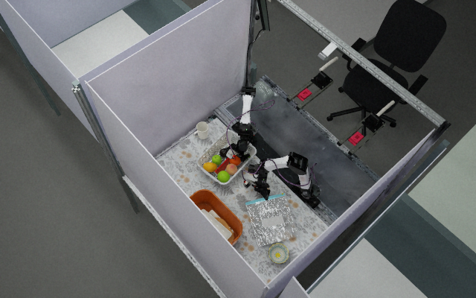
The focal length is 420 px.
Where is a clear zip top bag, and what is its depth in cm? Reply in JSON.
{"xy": [275, 226], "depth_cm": 261.4}
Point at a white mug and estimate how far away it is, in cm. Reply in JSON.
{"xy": [201, 129], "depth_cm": 291.9}
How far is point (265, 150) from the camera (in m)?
2.90
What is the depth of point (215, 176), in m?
2.78
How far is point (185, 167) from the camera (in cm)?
281.3
